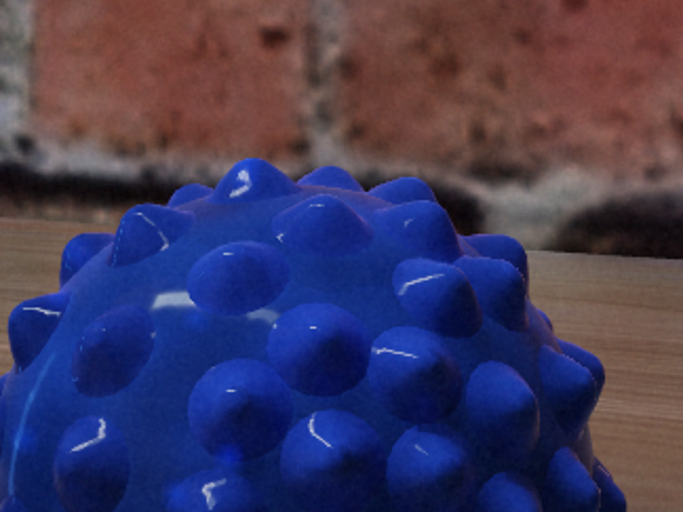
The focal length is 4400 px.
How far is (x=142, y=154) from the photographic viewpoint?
1017mm

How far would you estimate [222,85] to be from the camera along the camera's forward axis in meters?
0.997

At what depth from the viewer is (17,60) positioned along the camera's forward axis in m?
1.039

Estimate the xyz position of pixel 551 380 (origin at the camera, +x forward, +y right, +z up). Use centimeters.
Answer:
(41.5, 2.0, -1.2)

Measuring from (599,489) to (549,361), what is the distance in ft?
0.043

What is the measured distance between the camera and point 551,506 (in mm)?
411

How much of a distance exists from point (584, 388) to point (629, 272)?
1.534ft

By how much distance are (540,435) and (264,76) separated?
0.579 m

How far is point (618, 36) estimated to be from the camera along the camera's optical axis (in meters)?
0.924

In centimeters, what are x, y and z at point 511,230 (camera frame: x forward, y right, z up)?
(94.9, 3.7, 0.5)

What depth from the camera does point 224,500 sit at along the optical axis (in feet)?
1.304

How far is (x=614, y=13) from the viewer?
36.37 inches

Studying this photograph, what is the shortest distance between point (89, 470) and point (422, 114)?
56.1 centimetres

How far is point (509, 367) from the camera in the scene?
411 mm
